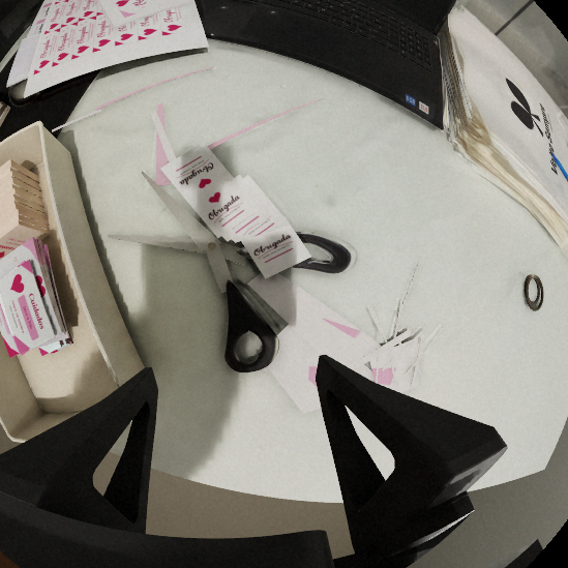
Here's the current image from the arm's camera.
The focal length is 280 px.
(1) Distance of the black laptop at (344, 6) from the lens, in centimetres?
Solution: 25.1 cm
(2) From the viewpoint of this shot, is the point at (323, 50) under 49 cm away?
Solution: yep
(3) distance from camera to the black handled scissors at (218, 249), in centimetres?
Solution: 22.4 cm
